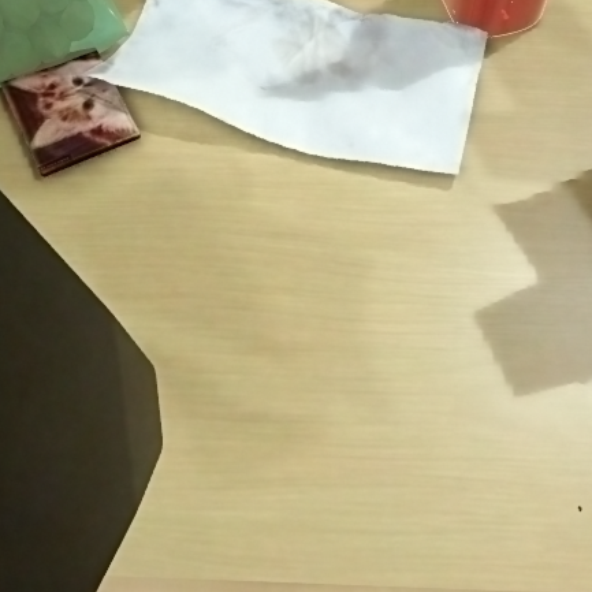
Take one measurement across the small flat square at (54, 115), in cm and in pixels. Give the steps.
Real size ≈ 7.5 cm
Edges: (20, 130), (118, 90)
Apparent size = √((118 - 20)² + (130 - 90)²) = 106 px
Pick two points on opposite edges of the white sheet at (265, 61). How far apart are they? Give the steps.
Real size ≈ 26.5 cm
Edges: (132, 31), (471, 108)
Apparent size = √((471 - 132)² + (108 - 31)²) = 348 px
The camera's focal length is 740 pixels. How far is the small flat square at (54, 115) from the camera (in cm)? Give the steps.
Depth = focal length · real size / apparent size = 740 · 7.5 / 106 = 52.4 cm
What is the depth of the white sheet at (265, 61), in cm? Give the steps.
Depth = focal length · real size / apparent size = 740 · 26.5 / 348 = 56.4 cm
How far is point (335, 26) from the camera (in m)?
0.57
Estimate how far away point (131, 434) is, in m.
0.08
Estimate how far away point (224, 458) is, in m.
0.44
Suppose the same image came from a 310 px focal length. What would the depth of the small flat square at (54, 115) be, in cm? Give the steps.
Depth = focal length · real size / apparent size = 310 · 7.5 / 106 = 21.9 cm
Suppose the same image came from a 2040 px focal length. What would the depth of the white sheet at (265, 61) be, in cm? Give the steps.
Depth = focal length · real size / apparent size = 2040 · 26.5 / 348 = 155.3 cm
